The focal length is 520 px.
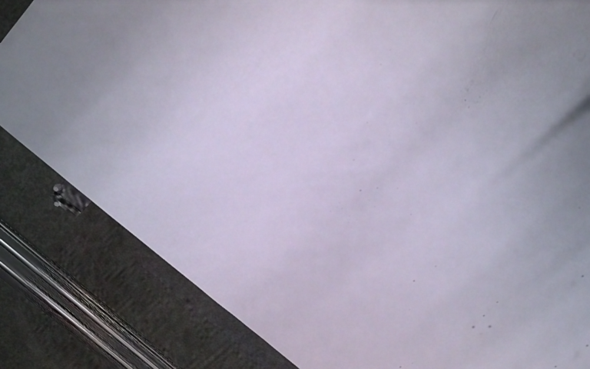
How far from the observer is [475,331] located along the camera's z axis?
329 mm

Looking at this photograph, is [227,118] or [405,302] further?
[405,302]

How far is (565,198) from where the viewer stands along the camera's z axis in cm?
30.0

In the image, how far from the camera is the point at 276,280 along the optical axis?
32.0 centimetres

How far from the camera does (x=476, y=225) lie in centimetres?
30.6

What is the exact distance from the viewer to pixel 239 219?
1.008ft

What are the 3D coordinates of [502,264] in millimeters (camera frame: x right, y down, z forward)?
(124, 48, 314)

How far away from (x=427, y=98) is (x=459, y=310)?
13.5 cm

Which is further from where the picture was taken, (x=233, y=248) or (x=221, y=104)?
(x=233, y=248)

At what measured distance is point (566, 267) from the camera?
0.314m

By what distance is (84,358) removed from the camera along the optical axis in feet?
3.783

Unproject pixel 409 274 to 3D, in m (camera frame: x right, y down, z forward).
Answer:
(0.069, 0.055, 0.317)

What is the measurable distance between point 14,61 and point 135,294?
891 mm

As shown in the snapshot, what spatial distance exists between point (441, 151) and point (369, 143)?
41mm

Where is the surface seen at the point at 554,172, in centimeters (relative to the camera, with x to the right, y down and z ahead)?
(14.6, -0.7, 29.5)

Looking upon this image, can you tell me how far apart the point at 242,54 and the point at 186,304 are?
911 mm

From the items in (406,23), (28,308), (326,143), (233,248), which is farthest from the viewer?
(28,308)

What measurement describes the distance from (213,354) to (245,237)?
0.911 meters

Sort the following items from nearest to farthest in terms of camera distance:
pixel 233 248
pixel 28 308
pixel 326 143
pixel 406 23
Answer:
pixel 406 23, pixel 326 143, pixel 233 248, pixel 28 308

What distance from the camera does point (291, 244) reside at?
31.2 cm

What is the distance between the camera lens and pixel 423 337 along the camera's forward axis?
0.332 metres
